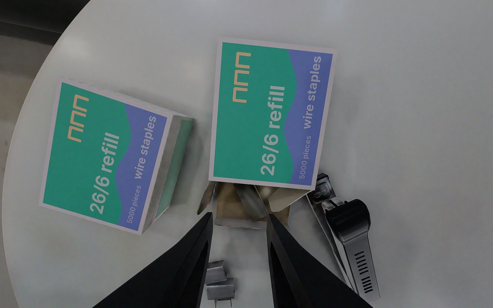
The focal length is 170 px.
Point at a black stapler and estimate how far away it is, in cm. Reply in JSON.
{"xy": [347, 238], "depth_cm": 8.4}
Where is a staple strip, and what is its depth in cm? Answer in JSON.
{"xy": [254, 207], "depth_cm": 11.4}
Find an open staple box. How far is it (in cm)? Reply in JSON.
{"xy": [290, 122], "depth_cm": 7.9}
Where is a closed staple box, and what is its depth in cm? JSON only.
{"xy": [126, 152], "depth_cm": 8.1}
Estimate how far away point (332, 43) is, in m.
0.105
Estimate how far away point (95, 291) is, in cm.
13.3
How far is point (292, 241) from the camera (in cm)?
7.0
